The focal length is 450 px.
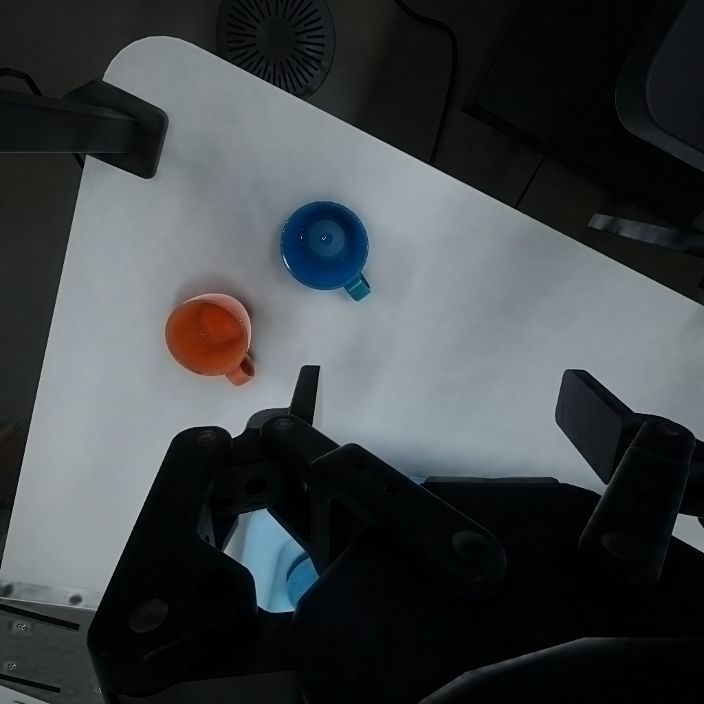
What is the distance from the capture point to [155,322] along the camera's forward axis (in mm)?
361

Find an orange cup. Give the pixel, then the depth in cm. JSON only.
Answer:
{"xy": [196, 334], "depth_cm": 35.6}

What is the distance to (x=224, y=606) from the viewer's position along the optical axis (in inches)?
2.68

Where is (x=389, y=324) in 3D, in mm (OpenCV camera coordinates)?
(30, -22, 363)

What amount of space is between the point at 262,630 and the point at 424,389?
1.057 feet

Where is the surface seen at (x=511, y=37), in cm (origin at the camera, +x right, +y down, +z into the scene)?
(23.8, -47.0, 67.2)

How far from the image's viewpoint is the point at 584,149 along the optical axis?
28.89 inches

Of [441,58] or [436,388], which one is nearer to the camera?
[436,388]

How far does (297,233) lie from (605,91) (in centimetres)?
65.7

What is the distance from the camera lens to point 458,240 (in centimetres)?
33.8

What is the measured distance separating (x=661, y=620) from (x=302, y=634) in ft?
0.18

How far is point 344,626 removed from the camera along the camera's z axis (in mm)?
67

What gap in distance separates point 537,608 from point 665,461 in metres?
0.05

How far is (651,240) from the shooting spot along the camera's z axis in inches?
17.89

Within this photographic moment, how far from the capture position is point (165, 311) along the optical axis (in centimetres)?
35.7

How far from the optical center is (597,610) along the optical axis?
0.230 ft

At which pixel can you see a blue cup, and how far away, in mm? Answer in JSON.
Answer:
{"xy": [315, 254], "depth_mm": 338}

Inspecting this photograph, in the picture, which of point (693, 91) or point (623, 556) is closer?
point (623, 556)

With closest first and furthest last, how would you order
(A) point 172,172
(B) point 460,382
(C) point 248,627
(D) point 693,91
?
(C) point 248,627
(D) point 693,91
(A) point 172,172
(B) point 460,382
